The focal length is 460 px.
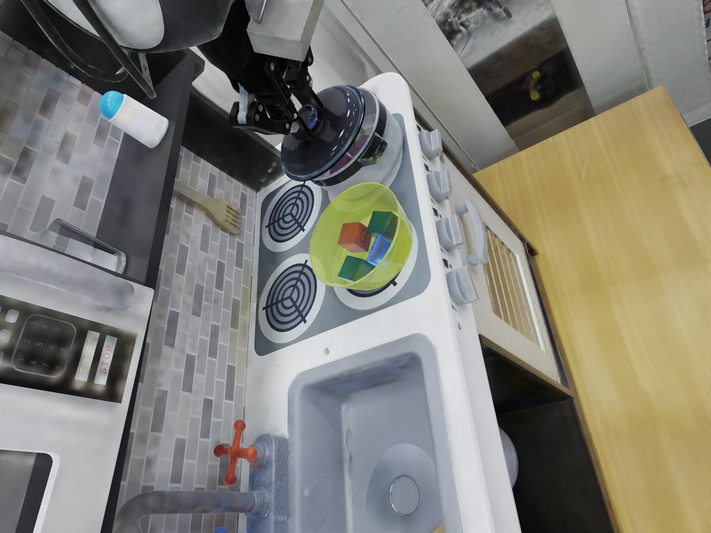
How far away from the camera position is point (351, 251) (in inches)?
20.57

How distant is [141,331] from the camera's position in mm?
332

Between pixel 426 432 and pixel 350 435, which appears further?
pixel 350 435

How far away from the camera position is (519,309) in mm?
724

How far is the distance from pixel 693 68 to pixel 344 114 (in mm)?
990

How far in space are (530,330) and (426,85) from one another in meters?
0.60

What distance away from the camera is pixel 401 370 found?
1.541 feet

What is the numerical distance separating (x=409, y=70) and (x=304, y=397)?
770 millimetres

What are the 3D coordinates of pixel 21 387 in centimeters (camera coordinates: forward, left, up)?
(26.4, 19.3, -7.0)

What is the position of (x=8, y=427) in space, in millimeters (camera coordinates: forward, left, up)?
(254, 193, -89)

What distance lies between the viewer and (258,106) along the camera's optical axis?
39.7 centimetres

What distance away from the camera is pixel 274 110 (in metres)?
0.46

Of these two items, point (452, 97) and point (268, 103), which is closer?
point (268, 103)

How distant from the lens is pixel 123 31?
0.20 meters

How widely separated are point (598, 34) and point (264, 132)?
0.85m

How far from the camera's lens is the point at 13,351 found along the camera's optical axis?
266 millimetres
